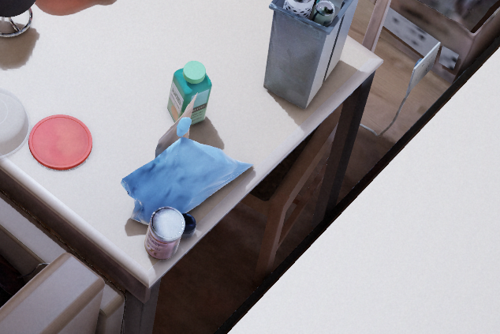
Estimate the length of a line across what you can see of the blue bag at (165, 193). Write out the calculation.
Actual size ~ 25.3 cm
Opposite edges: (138, 221), (212, 146)
Apparent size = sqrt((212 - 138)**2 + (221 - 146)**2) = 105 px
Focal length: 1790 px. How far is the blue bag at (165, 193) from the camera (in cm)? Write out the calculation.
Depth = focal length * actual size / apparent size = 1790 * 25.3 / 105 = 431.3 cm
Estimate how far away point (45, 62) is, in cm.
456.9
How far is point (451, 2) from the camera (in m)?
5.50
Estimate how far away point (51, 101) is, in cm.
449.9
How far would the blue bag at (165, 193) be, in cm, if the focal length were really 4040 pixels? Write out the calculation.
Depth = focal length * actual size / apparent size = 4040 * 25.3 / 105 = 973.4 cm
